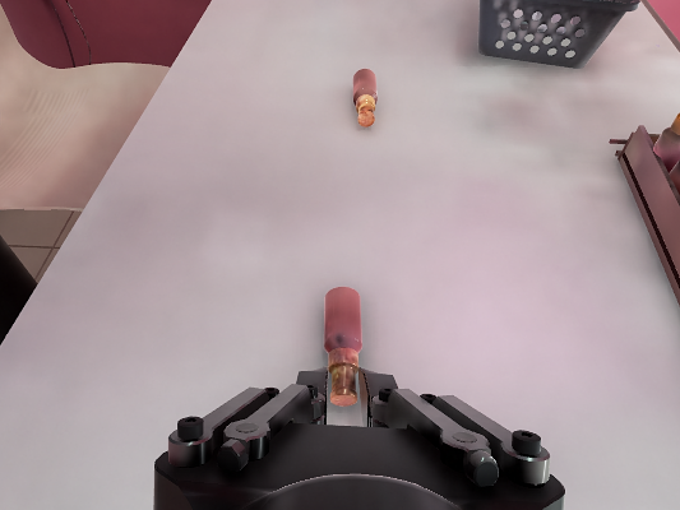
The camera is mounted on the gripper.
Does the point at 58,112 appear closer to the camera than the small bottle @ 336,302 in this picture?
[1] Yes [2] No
[2] No

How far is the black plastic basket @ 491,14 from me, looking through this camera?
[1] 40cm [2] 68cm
[1] 40cm

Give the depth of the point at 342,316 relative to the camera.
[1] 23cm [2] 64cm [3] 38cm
[1] 23cm

